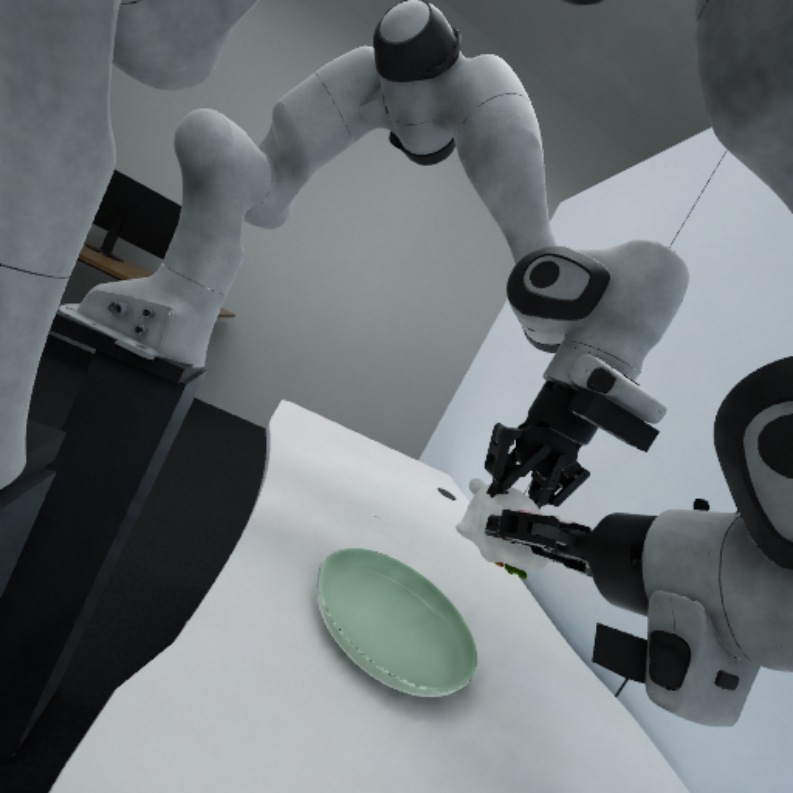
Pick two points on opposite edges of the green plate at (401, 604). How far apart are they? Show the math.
Physical size ≈ 19.8 cm
Opposite edges: (327, 556), (459, 688)
Apparent size = √((459 − 327)² + (688 − 556)²) = 187 px
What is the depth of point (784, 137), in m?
0.222
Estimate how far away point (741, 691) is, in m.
0.242
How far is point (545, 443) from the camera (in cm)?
43.7
